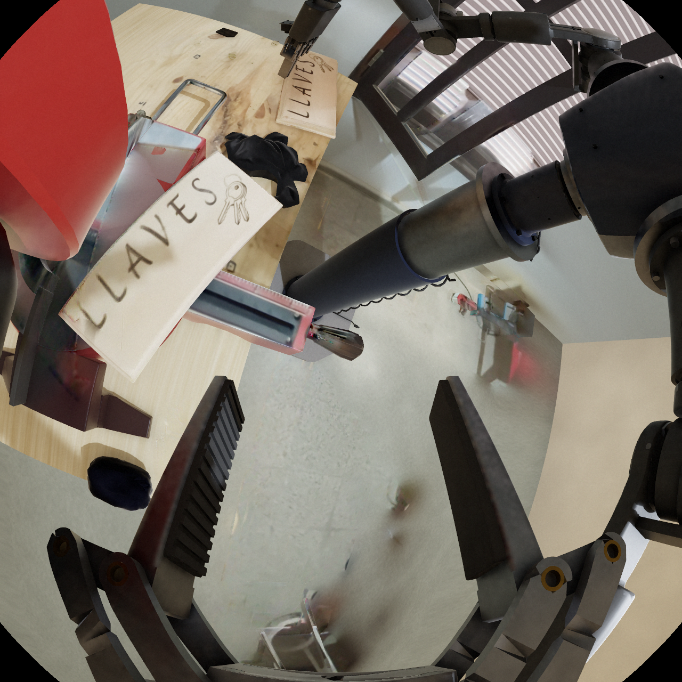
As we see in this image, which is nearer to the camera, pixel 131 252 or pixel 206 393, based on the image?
pixel 206 393

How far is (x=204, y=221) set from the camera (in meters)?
0.32

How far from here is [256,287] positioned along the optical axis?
0.37 meters

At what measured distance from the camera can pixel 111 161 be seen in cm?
7.1

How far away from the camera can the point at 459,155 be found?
2.681 ft

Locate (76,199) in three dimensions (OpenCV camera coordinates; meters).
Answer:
(-0.080, -0.043, 0.060)

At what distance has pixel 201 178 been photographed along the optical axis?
0.32 meters

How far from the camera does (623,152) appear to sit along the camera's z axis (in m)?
0.18

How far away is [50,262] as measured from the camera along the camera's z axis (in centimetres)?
24.1

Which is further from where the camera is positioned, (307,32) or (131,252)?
(307,32)

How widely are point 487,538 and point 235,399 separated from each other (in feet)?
0.29

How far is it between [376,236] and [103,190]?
2.124ft

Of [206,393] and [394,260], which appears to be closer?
[206,393]

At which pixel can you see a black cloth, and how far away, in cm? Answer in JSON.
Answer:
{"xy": [274, 151], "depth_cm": 43.5}

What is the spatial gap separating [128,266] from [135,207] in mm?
86

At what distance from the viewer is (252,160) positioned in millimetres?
422

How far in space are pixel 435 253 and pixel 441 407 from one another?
514 mm

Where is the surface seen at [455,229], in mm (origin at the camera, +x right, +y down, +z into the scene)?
(199, -195, 482)
